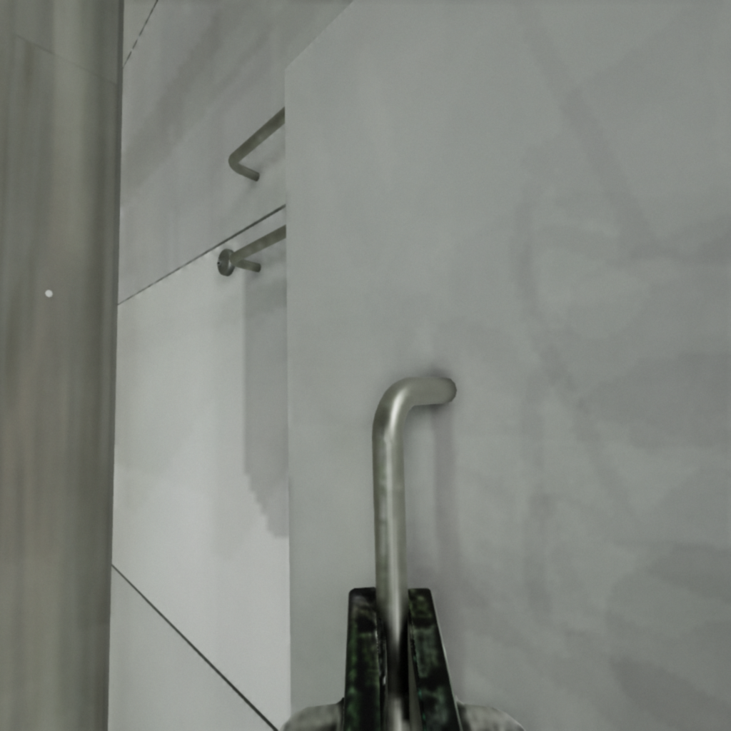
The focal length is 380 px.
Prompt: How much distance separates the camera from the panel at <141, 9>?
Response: ~57.5 cm.

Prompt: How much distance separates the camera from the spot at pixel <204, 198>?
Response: ~40.3 cm.

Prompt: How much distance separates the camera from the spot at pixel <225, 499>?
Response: ~34.9 cm.

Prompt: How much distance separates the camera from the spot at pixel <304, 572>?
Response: ~15.2 cm.

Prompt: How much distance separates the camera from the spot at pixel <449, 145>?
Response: ~11.3 cm.

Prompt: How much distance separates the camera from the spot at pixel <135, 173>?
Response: ~56.7 cm.

